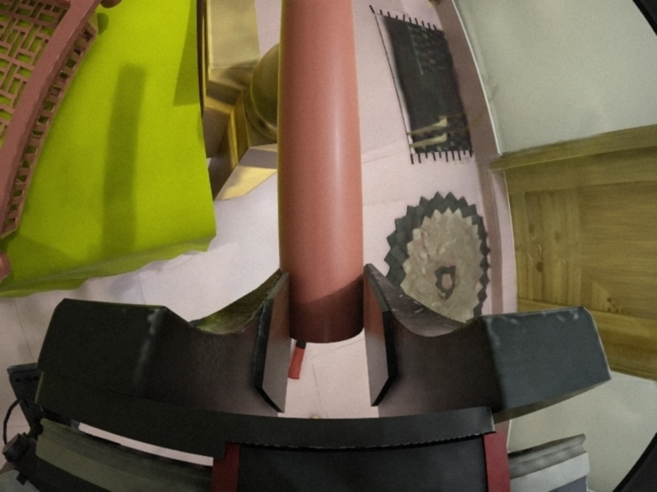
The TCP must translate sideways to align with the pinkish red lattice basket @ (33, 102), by 24.8 centimetres to the left.
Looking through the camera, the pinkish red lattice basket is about 16.3 centimetres away.
